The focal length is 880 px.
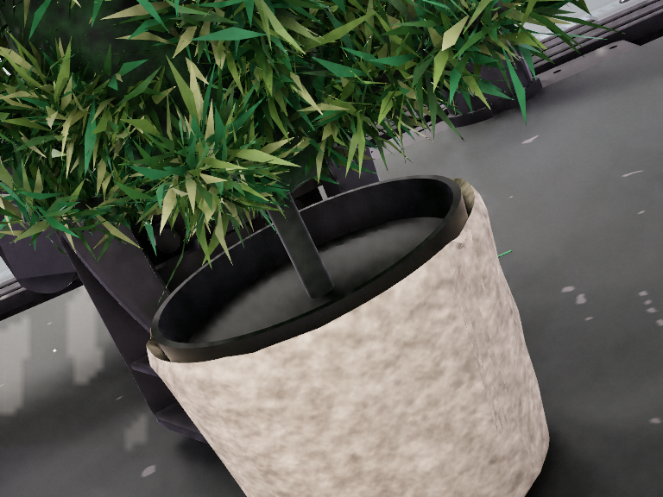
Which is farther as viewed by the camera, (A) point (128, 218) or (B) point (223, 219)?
(A) point (128, 218)

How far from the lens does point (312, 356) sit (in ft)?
0.586

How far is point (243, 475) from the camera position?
0.207 m

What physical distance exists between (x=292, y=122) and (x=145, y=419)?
0.210 m

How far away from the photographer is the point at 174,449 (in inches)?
12.56

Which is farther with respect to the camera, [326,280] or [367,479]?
[326,280]

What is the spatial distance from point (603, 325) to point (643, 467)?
0.234 ft

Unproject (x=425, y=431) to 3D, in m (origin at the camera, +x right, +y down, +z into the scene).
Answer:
(0.020, 0.040, 0.190)

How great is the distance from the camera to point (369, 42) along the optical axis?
0.168 meters

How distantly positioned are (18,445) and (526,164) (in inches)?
10.86

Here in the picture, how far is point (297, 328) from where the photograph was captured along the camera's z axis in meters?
0.180

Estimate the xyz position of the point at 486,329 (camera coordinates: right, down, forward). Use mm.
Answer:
(35, 18, 197)

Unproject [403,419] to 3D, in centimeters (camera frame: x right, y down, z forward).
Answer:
(1.5, 3.7, 18.7)

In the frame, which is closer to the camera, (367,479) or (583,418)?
(367,479)

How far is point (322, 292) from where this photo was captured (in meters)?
0.219

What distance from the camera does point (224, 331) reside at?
0.226 meters

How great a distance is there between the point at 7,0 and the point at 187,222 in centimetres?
6.7

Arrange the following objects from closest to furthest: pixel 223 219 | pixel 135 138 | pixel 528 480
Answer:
pixel 223 219 → pixel 135 138 → pixel 528 480

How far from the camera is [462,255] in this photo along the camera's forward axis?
192mm

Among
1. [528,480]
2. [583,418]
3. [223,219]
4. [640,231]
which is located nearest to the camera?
[223,219]

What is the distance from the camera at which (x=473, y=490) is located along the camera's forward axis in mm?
199

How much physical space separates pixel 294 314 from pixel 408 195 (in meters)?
0.050

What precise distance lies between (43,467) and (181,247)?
11.2 centimetres
